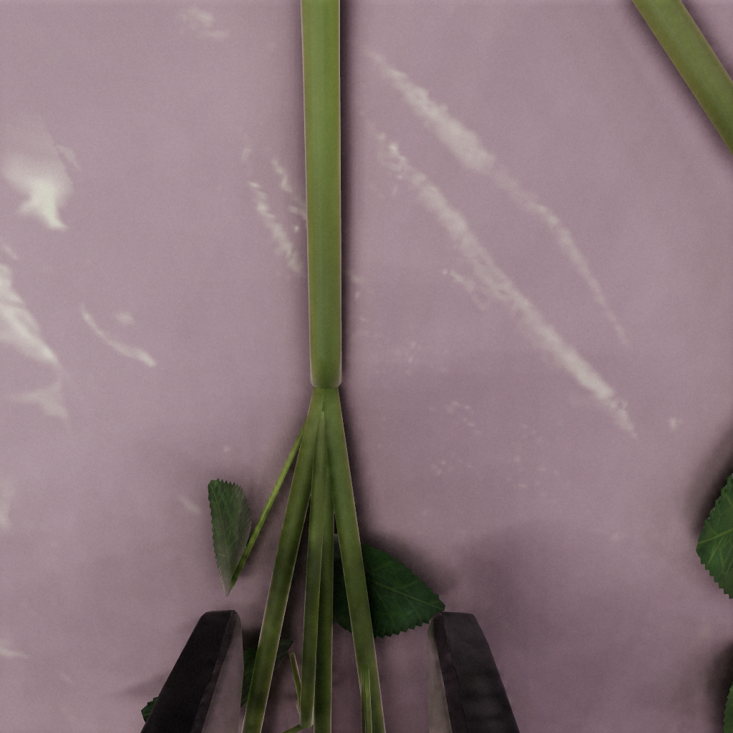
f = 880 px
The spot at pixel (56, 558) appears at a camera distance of 17 centimetres.
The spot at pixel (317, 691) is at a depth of 17 centimetres.
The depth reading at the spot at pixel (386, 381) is 15 centimetres.
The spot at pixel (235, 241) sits 15 centimetres from the camera.
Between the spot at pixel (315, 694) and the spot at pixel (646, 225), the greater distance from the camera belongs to the spot at pixel (315, 694).
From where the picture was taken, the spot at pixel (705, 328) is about 15 centimetres away.
